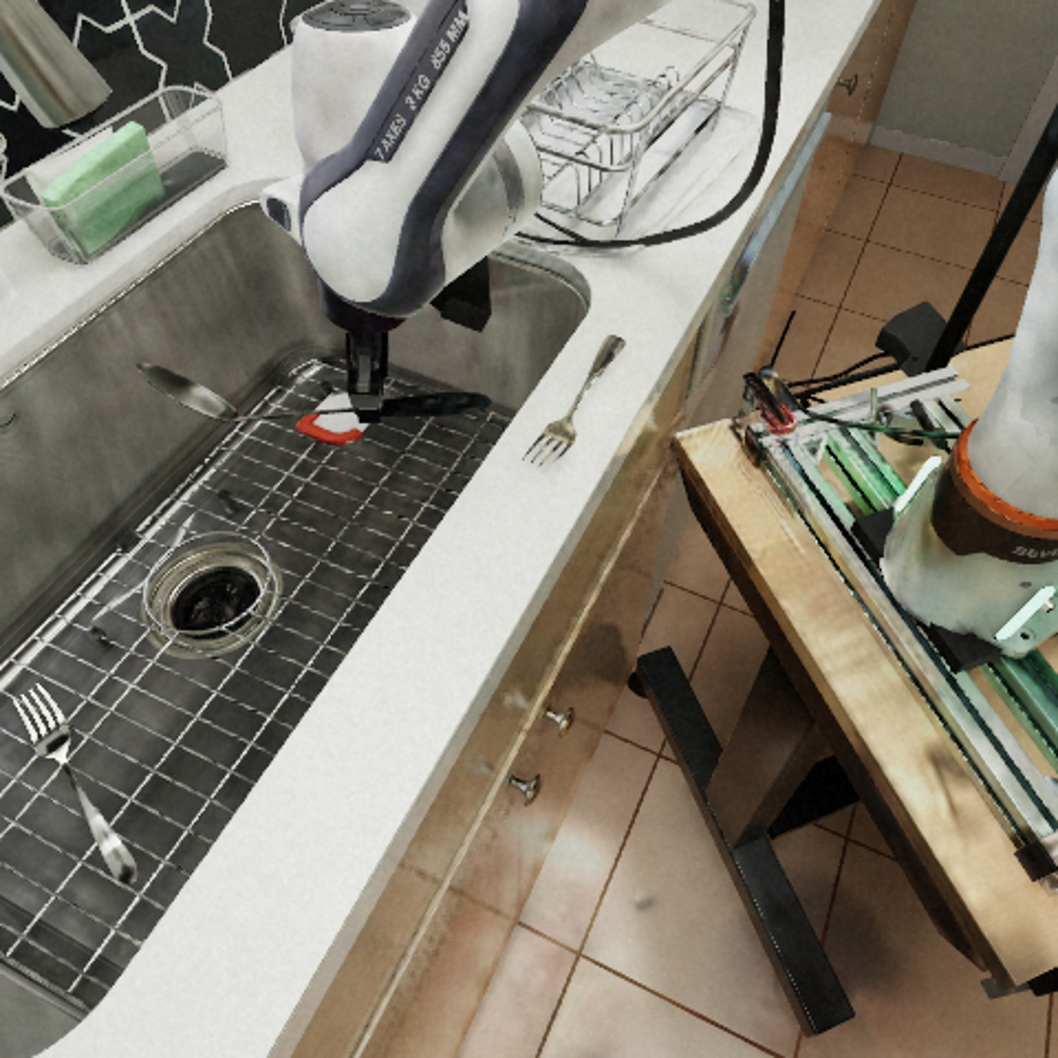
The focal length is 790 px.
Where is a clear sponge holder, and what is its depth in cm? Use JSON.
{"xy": [192, 139], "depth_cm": 77.8}
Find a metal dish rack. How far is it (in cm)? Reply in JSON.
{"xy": [746, 23], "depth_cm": 80.5}
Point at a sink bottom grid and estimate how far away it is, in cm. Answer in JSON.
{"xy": [104, 642], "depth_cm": 76.3}
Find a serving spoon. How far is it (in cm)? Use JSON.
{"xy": [170, 384], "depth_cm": 75.9}
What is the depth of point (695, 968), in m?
1.219
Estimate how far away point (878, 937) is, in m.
1.254
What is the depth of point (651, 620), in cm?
157.7
